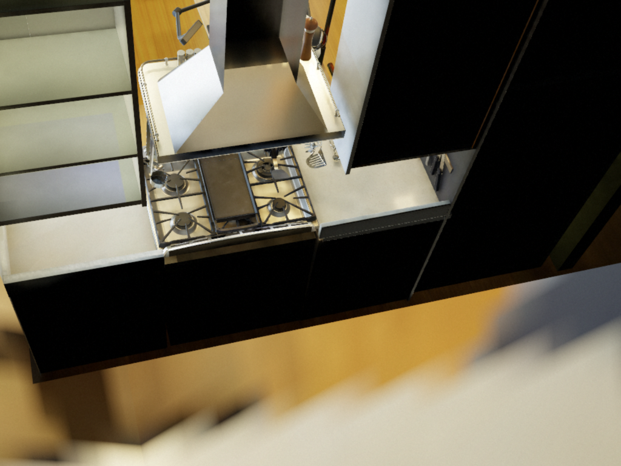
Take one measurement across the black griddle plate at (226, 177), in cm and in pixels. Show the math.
Physical size: about 21.8 cm
Opposite edges: (207, 198), (250, 187)
Size in the image = sqrt((250 - 207)^2 + (198 - 187)^2) = 44 px
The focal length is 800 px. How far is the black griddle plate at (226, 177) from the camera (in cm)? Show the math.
Depth = focal length * physical size / size in the image = 800 * 21.8 / 44 = 396.4 cm
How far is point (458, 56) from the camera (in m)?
3.065
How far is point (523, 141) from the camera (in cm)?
377.0
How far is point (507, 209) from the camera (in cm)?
429.4
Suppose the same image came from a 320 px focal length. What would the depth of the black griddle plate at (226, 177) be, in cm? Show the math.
Depth = focal length * physical size / size in the image = 320 * 21.8 / 44 = 158.5 cm
